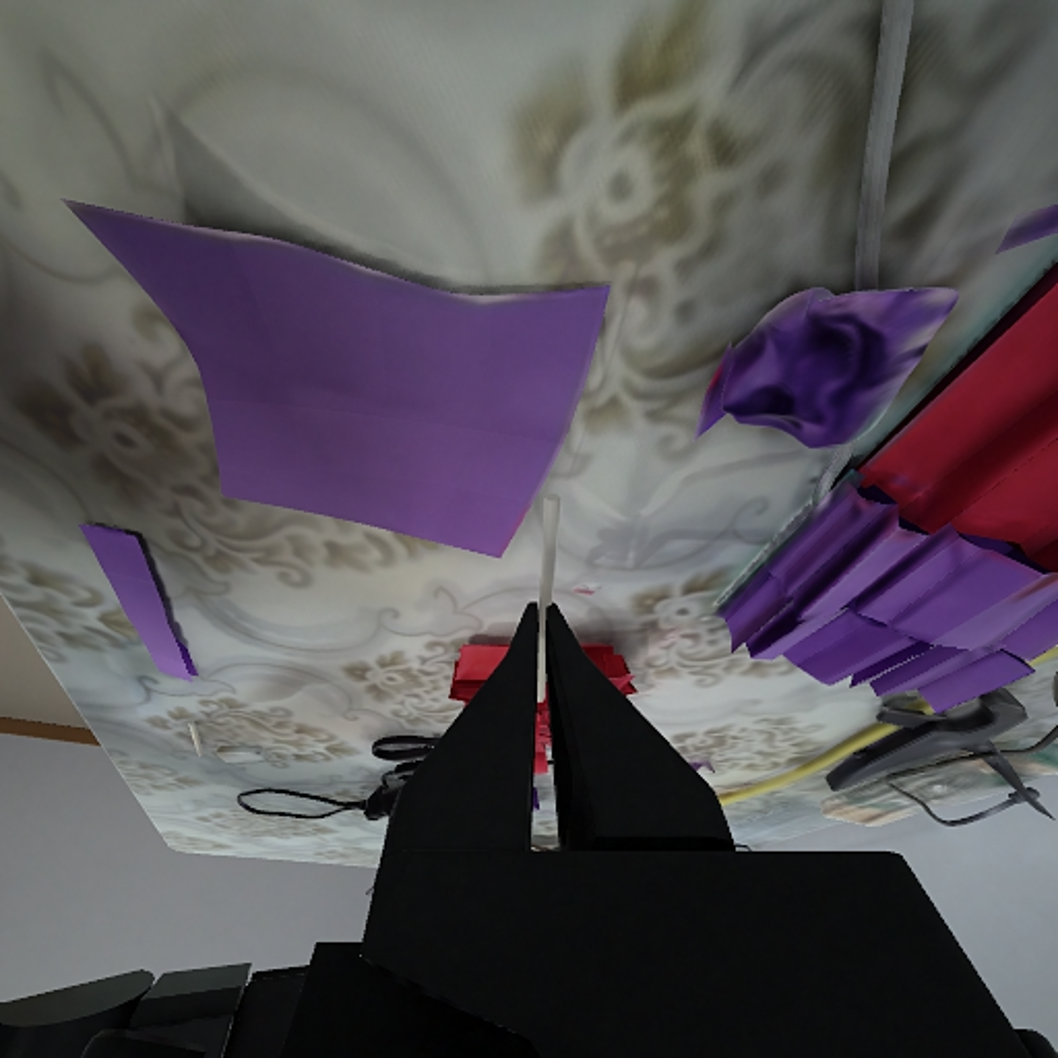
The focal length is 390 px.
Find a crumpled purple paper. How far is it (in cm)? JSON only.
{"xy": [833, 372], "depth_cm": 12.1}
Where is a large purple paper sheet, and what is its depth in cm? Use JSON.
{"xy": [315, 401], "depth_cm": 15.8}
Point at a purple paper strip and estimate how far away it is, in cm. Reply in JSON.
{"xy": [122, 569], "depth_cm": 21.8}
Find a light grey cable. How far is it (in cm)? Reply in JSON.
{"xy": [873, 213], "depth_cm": 11.8}
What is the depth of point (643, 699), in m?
0.323
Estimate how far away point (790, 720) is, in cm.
34.8
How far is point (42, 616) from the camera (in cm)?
25.0
